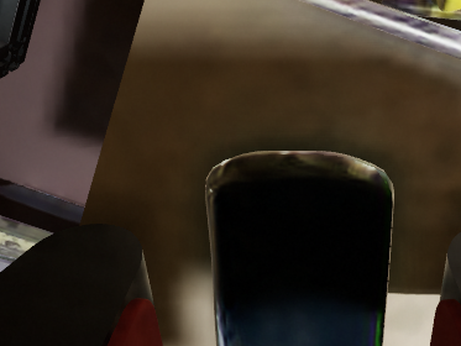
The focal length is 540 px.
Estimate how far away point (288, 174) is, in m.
0.122
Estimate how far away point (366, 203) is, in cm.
12.5
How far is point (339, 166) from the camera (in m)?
0.123
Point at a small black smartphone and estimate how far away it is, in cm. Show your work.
Position in the image: (289, 294)
Edge pixels: (212, 292), (388, 292)
Span in the image = 388 − 212 = 176 px
Physical span ≈ 4.4 cm
Depth = focal length × physical span / span in the image = 540 × 4.4 / 176 = 13.5 cm
